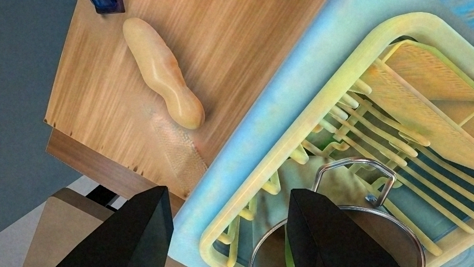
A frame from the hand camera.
Q: Does the yellow dish rack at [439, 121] appear on the left or right relative to the tool tip?
A) left B) right
A: B)
Q: How far should the hand move laterally to line up with the surface at [340, 167]?
A) 3.1 inches left B) 3.1 inches right
A: B)
Q: How much space is there between your fingertips and the surface at [442, 92]?
A) 4.9 inches B) 10.7 inches
A: A)
Q: What forward distance along the tool axis separates the fingertips from the yellow dish rack?
A) 2.6 inches B) 1.3 inches C) 5.3 inches
A: B)
